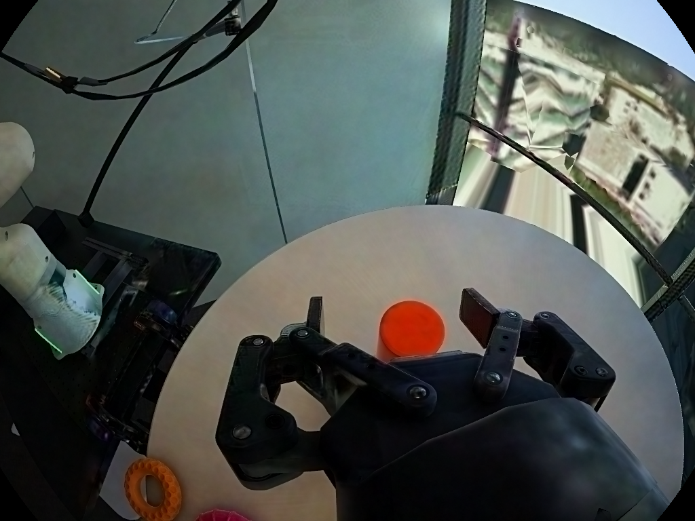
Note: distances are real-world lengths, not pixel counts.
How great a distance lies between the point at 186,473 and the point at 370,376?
0.34 m

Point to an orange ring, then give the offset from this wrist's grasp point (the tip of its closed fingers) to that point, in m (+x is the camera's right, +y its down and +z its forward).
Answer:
(134,486), offset (-0.291, 0.255, 0.013)

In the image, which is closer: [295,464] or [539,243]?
[295,464]

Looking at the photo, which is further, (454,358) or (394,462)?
(454,358)

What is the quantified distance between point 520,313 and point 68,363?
844 millimetres

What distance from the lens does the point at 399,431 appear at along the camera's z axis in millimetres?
66

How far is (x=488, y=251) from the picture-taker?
463mm

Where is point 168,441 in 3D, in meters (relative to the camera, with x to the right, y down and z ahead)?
(-0.230, 0.233, 0.253)

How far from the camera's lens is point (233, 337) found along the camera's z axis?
361mm

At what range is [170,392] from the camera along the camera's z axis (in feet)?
0.98

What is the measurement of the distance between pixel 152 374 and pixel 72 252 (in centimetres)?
58.5

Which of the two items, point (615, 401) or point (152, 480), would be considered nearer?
point (152, 480)

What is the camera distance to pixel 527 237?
48.8 cm

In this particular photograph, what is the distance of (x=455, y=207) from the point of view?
546 millimetres

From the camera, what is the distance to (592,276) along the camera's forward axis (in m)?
0.41

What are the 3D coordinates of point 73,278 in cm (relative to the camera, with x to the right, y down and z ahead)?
(-49.6, 3.3, 33.0)

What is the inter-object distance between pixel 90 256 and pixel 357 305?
757 mm

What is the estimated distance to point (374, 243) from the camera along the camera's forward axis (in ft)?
1.57
